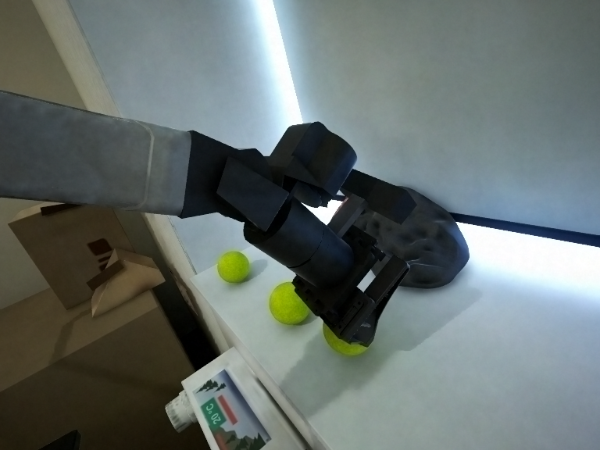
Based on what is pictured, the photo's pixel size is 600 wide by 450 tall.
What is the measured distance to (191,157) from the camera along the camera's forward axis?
0.204 m

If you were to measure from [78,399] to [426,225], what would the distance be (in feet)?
3.323

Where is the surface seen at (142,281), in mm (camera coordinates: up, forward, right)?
(-185, 1045, -515)

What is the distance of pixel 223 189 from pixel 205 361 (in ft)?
5.352

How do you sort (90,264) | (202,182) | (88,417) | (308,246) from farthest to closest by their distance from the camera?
(90,264)
(88,417)
(308,246)
(202,182)

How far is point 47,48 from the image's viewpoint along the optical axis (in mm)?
1196

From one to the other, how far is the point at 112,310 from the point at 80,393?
0.230m

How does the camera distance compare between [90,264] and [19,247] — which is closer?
[90,264]

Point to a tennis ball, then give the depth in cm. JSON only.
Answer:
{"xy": [230, 261], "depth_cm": 63.4}

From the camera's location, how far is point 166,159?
19.6 centimetres

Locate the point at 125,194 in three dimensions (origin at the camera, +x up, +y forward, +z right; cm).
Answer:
(1.8, 19.1, -10.4)

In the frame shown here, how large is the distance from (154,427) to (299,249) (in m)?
1.070

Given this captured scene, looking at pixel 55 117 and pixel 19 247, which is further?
pixel 19 247

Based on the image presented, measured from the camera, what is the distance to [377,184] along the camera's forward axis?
0.317 metres

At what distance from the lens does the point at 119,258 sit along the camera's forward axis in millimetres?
997

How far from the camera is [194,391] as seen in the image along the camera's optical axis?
2.137 feet

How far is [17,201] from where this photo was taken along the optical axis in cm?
123.2

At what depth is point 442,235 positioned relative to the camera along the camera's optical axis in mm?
537
